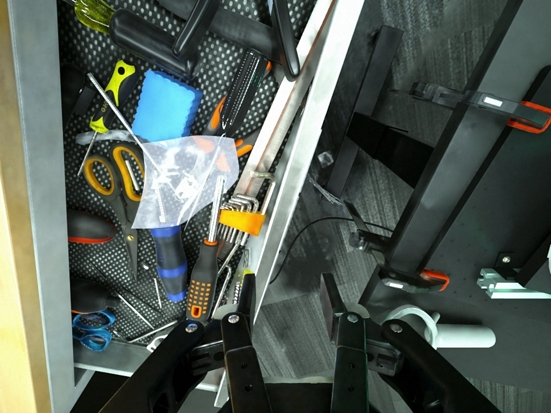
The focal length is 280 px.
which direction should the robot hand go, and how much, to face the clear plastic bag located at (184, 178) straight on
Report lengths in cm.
10.3 cm to the left, then 3.9 cm up
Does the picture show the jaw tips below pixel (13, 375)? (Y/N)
N
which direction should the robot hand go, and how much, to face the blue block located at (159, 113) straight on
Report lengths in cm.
11.7 cm to the left, then 10.3 cm up
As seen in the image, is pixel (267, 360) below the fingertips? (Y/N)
Y
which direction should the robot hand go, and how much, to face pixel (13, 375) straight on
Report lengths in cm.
27.1 cm to the left, then 14.4 cm down
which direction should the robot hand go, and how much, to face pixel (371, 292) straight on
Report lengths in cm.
13.9 cm to the right, then 15.9 cm down
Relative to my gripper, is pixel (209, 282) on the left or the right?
left
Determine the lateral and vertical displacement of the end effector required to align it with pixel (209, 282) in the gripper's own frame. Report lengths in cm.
8.5 cm to the left, then 8.2 cm down
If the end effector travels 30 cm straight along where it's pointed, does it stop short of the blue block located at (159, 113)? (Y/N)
N
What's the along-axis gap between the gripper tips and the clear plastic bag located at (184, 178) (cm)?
12.9 cm
